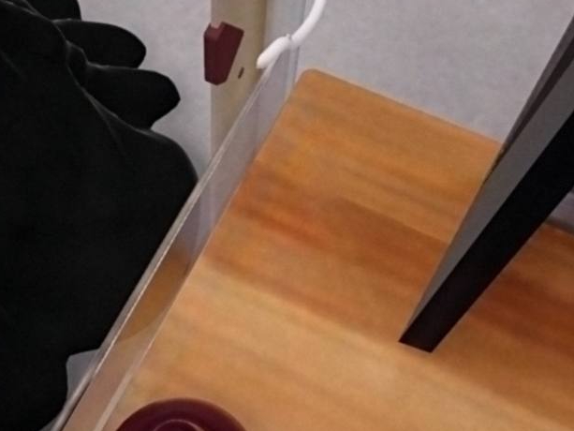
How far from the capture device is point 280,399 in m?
0.185

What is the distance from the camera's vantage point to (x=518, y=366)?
193mm

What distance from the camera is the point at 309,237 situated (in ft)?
0.670

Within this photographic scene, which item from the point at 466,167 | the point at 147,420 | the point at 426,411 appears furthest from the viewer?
the point at 466,167

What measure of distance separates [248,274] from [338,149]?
0.041m

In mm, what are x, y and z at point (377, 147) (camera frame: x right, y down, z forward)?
(22, -17, 217)

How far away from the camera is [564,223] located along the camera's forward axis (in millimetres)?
207

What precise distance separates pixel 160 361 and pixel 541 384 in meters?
0.083

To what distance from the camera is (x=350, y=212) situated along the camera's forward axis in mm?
208

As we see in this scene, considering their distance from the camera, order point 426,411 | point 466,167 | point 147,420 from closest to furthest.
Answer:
1. point 147,420
2. point 426,411
3. point 466,167

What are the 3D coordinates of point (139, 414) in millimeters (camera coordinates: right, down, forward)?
(-28, 38, 160)

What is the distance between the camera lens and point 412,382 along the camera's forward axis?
7.45 inches

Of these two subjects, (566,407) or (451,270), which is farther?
(566,407)

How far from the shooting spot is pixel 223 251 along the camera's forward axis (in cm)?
20.1

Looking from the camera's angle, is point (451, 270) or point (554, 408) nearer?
point (451, 270)

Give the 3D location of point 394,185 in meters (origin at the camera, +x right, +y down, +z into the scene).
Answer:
(0.026, -0.007, 0.213)

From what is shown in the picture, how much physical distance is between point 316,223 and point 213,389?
0.155 ft

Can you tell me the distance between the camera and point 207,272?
0.198 m

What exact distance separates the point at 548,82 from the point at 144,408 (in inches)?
3.89

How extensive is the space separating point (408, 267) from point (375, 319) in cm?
1.5

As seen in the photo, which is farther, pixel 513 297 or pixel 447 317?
pixel 513 297

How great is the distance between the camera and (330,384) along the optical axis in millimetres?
188

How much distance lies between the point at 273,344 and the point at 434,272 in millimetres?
42
